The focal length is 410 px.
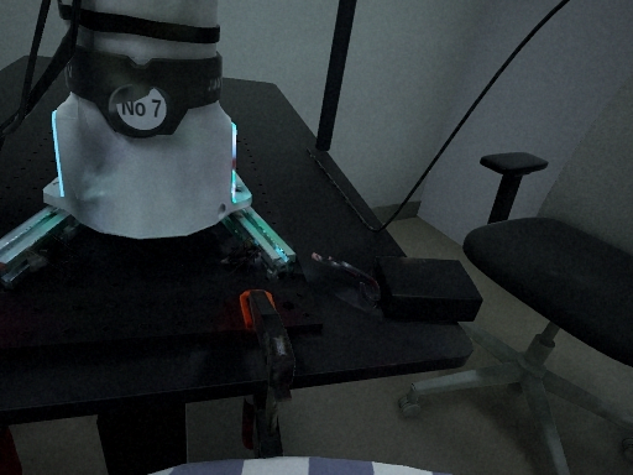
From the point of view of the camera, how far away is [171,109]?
12.02 inches

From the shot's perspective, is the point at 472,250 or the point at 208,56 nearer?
the point at 208,56

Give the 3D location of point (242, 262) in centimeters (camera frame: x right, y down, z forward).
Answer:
(-6.7, 2.3, 37.6)

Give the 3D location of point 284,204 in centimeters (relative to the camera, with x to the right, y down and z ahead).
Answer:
(-4.2, -4.3, 54.4)

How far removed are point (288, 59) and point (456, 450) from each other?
132.7 centimetres

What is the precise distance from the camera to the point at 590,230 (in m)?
1.15

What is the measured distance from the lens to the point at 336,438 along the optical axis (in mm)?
1084

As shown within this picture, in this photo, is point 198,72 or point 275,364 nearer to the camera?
point 275,364

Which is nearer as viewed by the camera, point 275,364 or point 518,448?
point 275,364

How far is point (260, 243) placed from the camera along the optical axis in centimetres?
38.4

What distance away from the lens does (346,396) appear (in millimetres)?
1203

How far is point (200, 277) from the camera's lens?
14.46 inches

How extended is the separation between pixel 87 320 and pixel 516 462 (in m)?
1.20

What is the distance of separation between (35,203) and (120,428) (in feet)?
0.80

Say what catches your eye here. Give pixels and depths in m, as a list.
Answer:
- office chair [591, 198]: 1.137 m
- black rectangular box [425, 292]: 0.376 m

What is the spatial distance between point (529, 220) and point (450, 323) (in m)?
0.92

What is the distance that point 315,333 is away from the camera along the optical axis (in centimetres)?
34.6

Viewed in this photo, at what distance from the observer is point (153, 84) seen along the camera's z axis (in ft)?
0.96
